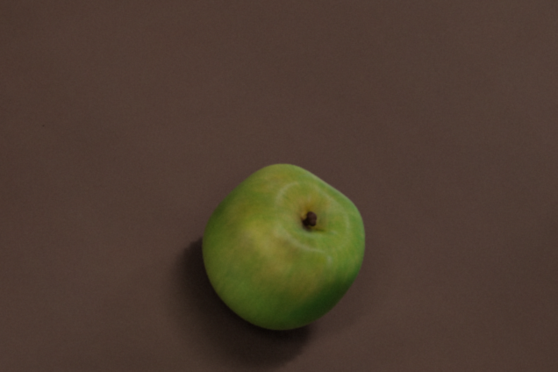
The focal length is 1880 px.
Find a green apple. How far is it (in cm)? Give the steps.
Position in the image: (261, 248)
Opposite edges: (226, 305), (339, 192)
Apparent span = √((339 - 226)² + (305 - 192)²) = 160 px
Physical span ≈ 8.3 cm
Distance from the camera = focal length × physical span / apparent span = 1880 × 8.3 / 160 = 97.5 cm
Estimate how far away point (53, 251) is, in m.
0.954
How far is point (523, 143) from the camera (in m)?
1.208
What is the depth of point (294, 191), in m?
0.967
